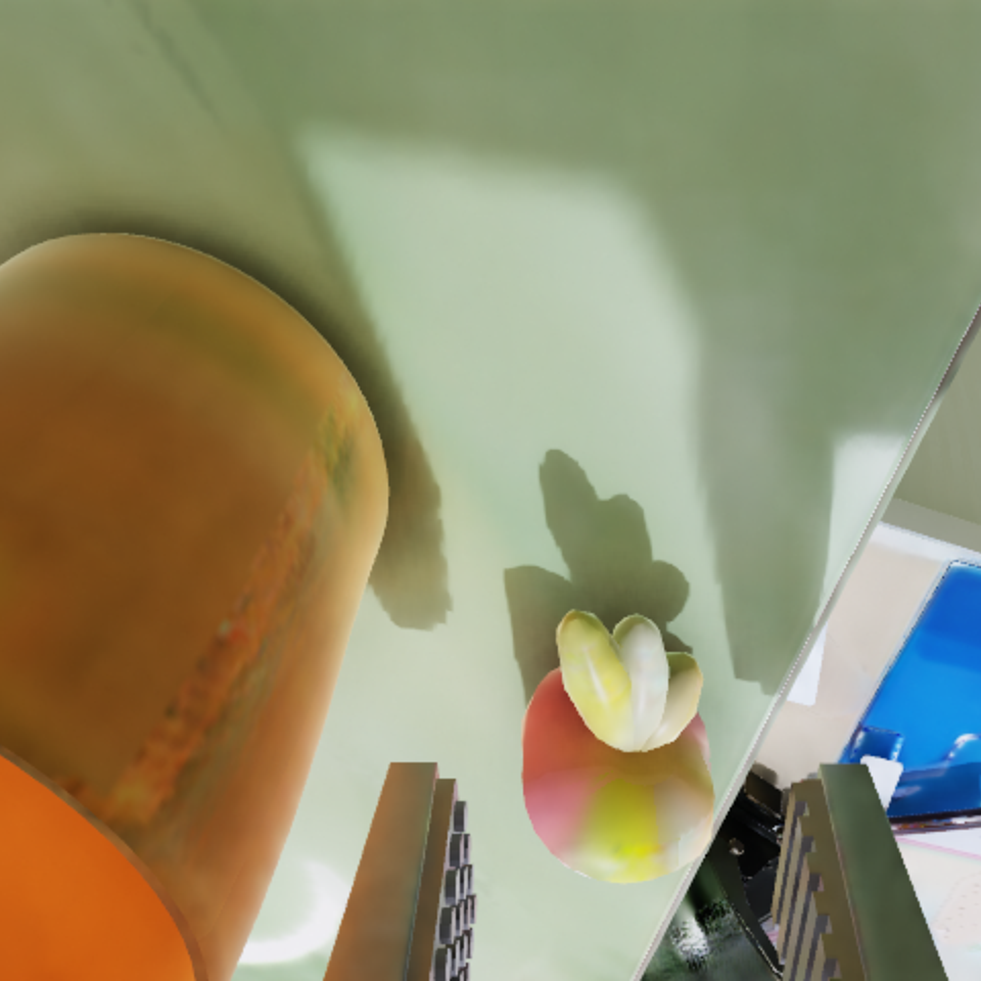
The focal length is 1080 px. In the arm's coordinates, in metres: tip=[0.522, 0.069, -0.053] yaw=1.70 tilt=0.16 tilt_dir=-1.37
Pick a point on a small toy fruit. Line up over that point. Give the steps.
Small toy fruit: at (610, 791)
Spot straight below the gripper: (631, 824)
Error right in the picture ≈ -0.003 m
Error up in the picture ≈ 0.003 m
Picture right, in the arm's axes = (cos(yaw), sin(yaw)) = (cos(1.70), sin(1.70)) = (-0.129, 0.992)
Picture up, in the arm's axes = (-sin(yaw), cos(yaw)) = (-0.992, -0.129)
Move = error right × picture right + error up × picture up = -0.003 × (-0.129, 0.992) + 0.003 × (-0.992, -0.129) = (-0.003, -0.003) m
Goal = tip + move = (0.522, 0.069) + (-0.003, -0.003) = (0.519, 0.066) m
Distance to move = √((-0.003)² + (-0.003)²) = 0.004 m
Lined up already (within 0.02 m)? 0.004 < 0.02, so yes
